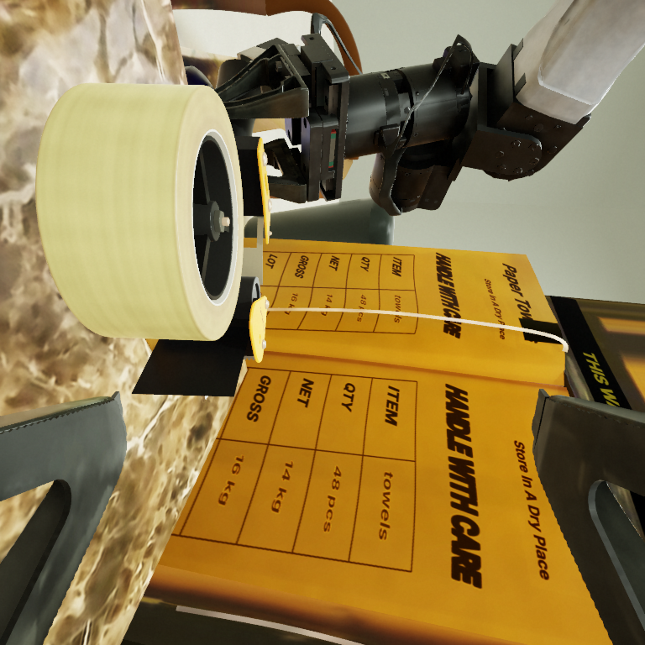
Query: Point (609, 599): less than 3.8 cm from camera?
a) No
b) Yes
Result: a)
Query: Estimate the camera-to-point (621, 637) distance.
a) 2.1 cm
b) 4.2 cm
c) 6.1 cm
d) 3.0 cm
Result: c)
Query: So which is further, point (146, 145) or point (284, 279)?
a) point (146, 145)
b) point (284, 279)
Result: b)
